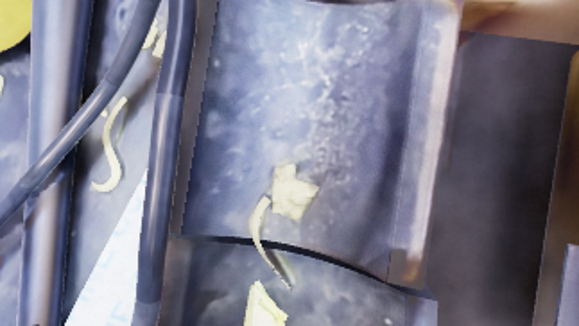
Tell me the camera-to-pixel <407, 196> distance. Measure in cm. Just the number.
7.9
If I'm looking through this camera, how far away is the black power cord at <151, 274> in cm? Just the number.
7.6
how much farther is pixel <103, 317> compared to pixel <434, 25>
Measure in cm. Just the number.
5.4
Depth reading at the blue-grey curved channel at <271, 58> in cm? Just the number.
8.9
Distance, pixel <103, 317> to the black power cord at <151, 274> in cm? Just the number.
7.2
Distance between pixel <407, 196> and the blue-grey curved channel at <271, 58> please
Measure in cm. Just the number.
4.3
